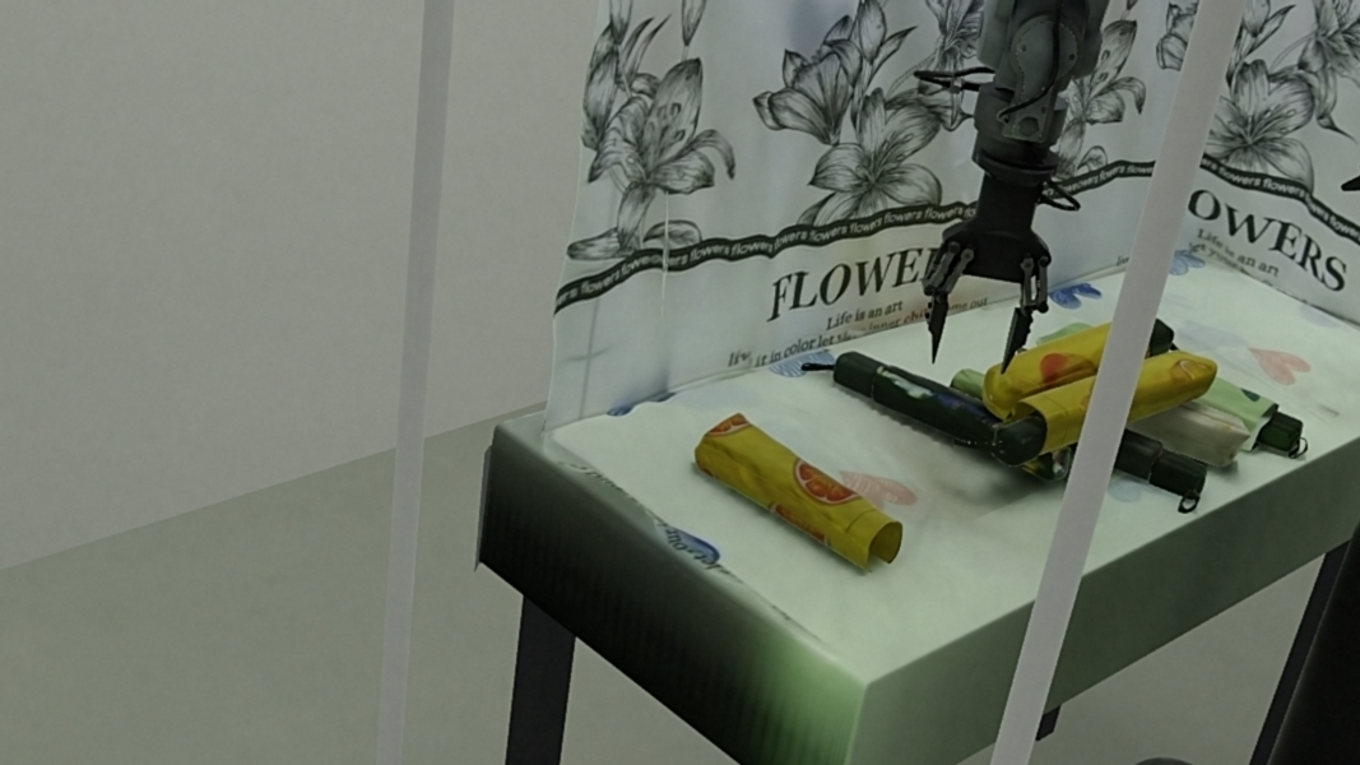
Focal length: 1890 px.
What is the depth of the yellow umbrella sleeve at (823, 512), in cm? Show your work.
Physical span: about 20.4 cm
Edge pixels: (707, 432), (893, 560)
Apparent span = sqrt((893 - 707)^2 + (560 - 432)^2) = 226 px
Depth = focal length * physical span / apparent span = 1890 * 20.4 / 226 = 170.6 cm
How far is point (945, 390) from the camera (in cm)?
179.5
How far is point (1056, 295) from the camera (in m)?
2.14
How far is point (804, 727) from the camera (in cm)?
150.0
